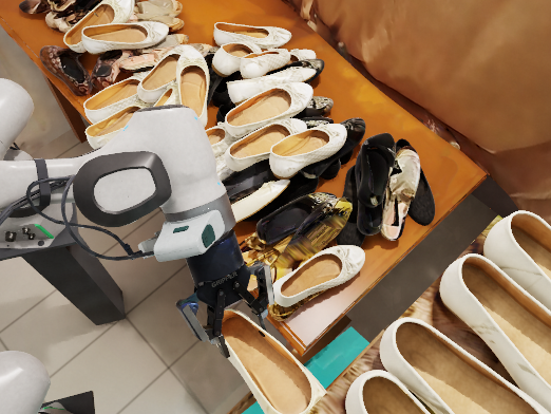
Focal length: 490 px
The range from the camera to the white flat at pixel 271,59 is 4.3 feet.
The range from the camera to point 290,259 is 3.8 feet.
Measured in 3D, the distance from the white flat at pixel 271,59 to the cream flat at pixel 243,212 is 1.5 feet.
